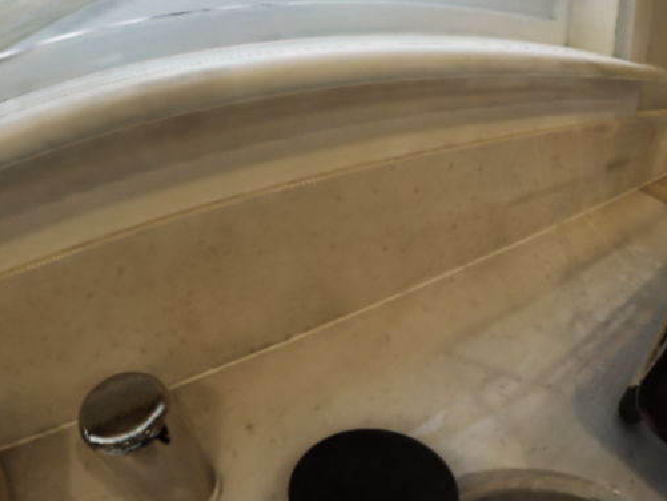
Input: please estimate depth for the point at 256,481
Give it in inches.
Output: Estimated at 7.2 inches.
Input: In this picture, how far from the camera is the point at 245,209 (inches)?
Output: Roughly 8.1 inches from the viewpoint.
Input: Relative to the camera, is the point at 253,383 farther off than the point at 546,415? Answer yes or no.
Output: Yes.
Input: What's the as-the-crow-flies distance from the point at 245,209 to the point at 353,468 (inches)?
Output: Just about 5.1 inches.
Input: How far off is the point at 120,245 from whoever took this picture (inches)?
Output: Maybe 7.1 inches.
